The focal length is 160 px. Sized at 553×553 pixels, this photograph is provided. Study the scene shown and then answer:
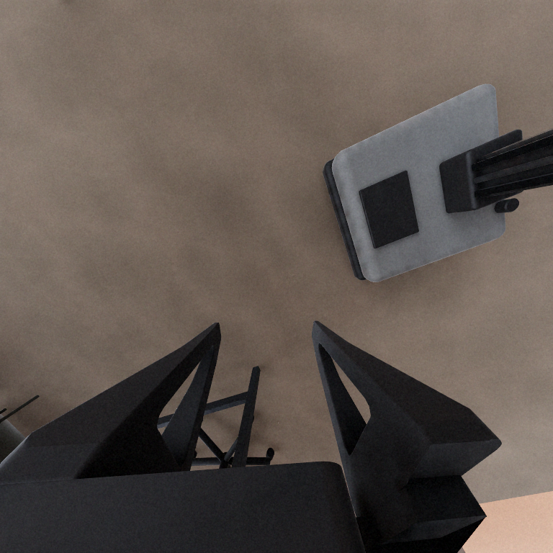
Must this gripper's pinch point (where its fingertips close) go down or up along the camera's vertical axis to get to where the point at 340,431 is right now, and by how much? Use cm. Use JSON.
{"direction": "down", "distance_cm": 3.7}

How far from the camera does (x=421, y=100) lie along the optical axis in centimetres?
60.5

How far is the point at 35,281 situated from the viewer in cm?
83.6

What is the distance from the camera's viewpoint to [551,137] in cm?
29.4

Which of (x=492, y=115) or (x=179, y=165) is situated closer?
(x=492, y=115)

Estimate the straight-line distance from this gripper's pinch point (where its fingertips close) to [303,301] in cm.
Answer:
72.7

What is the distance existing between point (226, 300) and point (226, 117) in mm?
778

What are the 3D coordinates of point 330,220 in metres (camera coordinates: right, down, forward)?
(0.239, -0.249, 0.721)

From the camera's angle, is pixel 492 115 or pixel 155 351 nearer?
pixel 492 115

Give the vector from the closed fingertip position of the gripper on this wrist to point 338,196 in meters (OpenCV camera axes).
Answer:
(0.236, -0.336, 0.490)

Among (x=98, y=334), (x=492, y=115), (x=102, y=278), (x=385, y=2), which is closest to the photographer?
(x=492, y=115)

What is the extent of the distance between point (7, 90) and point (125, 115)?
463 mm

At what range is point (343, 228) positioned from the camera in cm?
64.2

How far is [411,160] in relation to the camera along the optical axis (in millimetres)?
493

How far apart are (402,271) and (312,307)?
404 millimetres

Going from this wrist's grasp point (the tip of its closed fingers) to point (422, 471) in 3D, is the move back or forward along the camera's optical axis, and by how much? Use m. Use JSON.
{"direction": "back", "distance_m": 0.071}

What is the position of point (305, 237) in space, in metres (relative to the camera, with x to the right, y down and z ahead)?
(0.134, -0.177, 0.742)

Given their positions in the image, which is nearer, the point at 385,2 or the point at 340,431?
the point at 340,431

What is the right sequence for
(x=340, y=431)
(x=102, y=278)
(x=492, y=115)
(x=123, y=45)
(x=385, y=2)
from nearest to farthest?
(x=340, y=431) < (x=492, y=115) < (x=385, y=2) < (x=123, y=45) < (x=102, y=278)

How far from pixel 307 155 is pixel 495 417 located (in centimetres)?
182.1

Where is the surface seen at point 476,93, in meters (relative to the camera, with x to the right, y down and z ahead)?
(0.558, -0.512, 0.452)

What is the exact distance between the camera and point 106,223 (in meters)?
0.752

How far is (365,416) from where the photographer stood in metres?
1.001

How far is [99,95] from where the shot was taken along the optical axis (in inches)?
24.79

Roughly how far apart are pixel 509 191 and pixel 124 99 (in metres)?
1.266

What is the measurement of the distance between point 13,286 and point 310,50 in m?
1.749

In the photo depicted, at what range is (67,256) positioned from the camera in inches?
31.41
